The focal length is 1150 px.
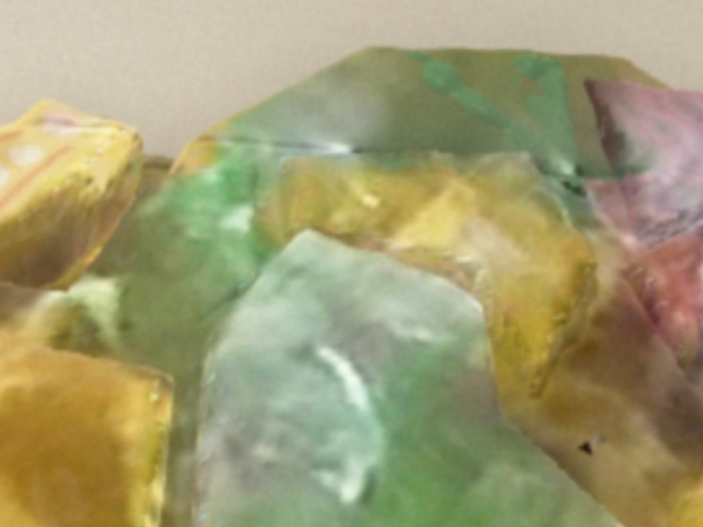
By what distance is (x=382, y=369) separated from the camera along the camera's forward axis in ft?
0.294

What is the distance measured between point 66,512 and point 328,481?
0.68 inches

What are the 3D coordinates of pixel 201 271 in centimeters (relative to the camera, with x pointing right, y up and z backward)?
(-1.4, -0.1, -11.1)

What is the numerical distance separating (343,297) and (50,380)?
23 millimetres

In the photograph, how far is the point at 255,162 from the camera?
12.3cm

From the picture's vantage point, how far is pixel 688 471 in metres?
0.099

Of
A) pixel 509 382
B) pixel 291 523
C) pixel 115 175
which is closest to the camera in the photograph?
pixel 291 523

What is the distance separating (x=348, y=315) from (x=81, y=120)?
0.151 feet

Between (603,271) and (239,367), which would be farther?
(603,271)

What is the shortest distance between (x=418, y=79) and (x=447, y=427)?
63mm

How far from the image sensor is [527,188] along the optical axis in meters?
0.119

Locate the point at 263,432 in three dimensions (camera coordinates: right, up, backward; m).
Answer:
(-0.006, -0.012, -0.085)

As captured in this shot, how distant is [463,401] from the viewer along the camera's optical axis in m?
0.087

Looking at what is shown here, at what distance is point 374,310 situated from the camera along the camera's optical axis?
0.094m

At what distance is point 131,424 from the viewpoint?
0.288 feet

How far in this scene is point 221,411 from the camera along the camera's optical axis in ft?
0.282

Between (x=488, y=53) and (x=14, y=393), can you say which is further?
(x=488, y=53)
